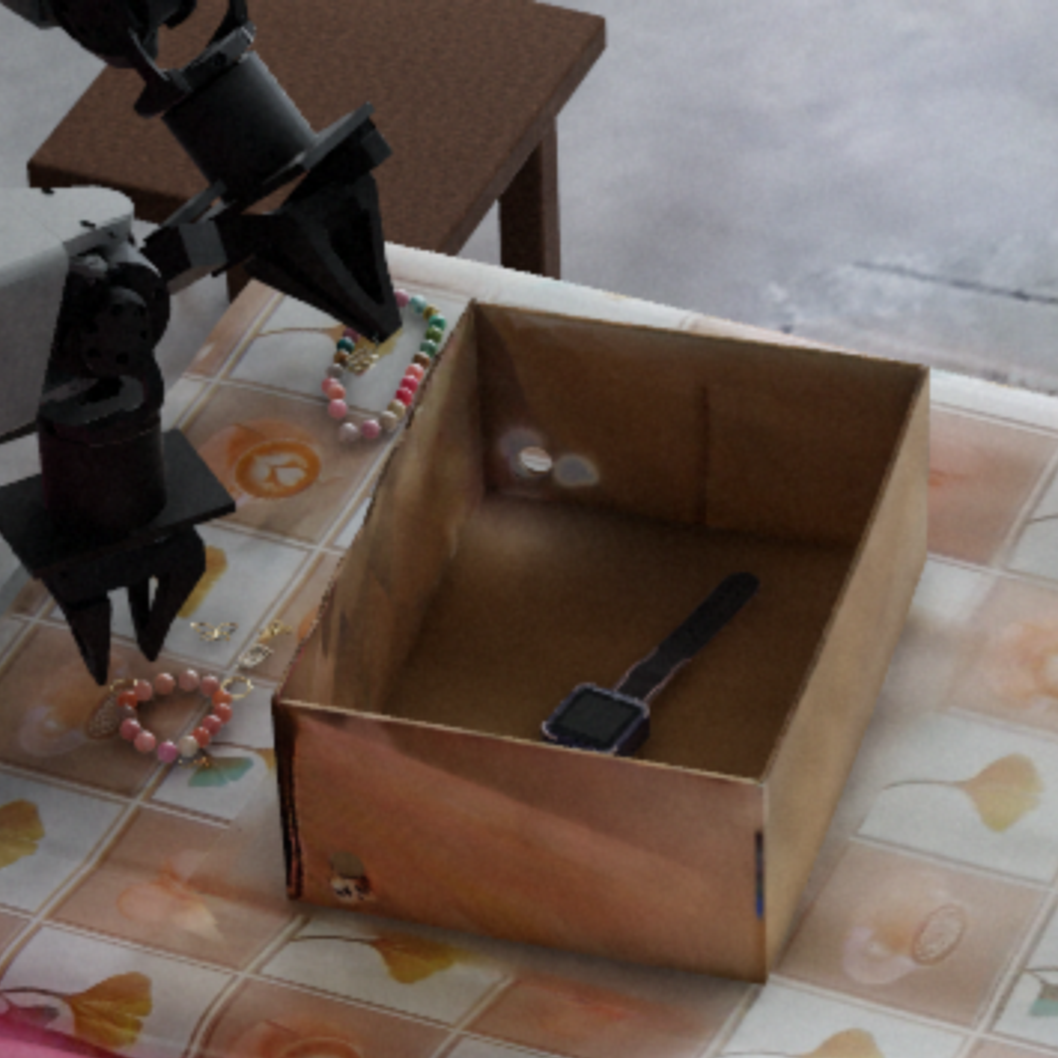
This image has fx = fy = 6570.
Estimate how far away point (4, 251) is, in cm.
287.3
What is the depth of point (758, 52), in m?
4.330
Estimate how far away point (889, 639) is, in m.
3.084
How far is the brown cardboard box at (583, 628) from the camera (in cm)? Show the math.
Physical size ≈ 26.3 cm
Opposite edges: (328, 582), (881, 682)
Size in the image = √((881 - 328)² + (682 - 582)²) = 562 px
Depth = focal length × physical size / size in the image = 6570 × 26.3 / 562 = 307.5 cm
